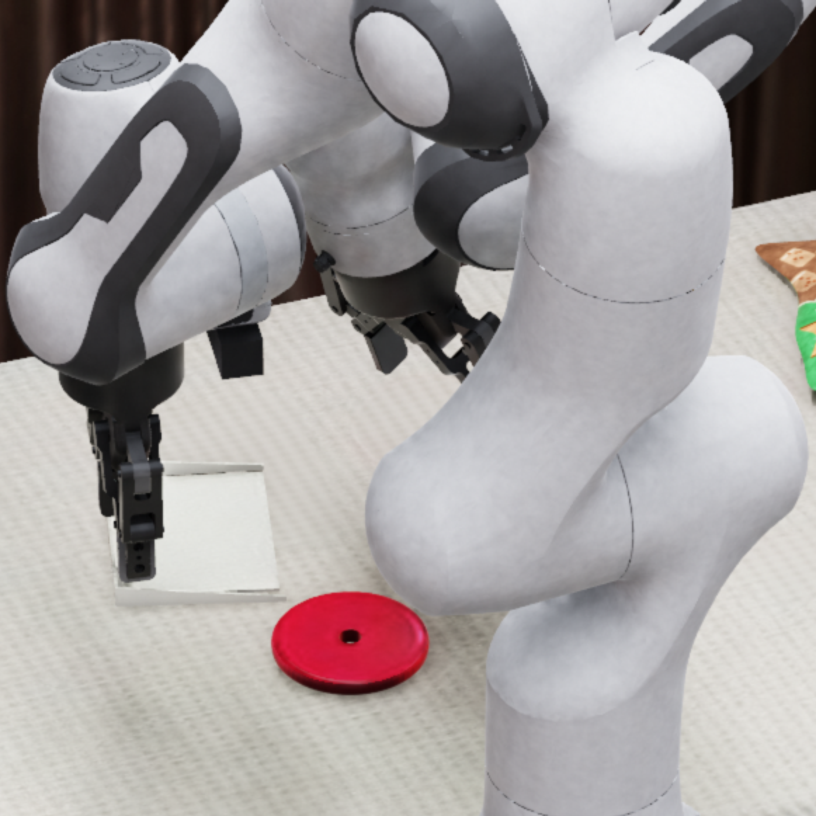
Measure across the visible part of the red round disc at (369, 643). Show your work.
Physical size ≈ 9.7 cm
Edges: (271, 643), (429, 643)
Apparent size = 429 - 271 = 158 px
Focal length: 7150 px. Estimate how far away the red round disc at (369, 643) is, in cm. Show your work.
Depth = focal length · physical size / apparent size = 7150 · 9.7 / 158 = 439.0 cm
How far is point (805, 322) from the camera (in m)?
4.646
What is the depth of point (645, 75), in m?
3.729
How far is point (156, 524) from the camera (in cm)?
422.0
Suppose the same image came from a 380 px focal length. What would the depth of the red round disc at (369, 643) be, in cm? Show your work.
Depth = focal length · physical size / apparent size = 380 · 9.7 / 158 = 23.3 cm
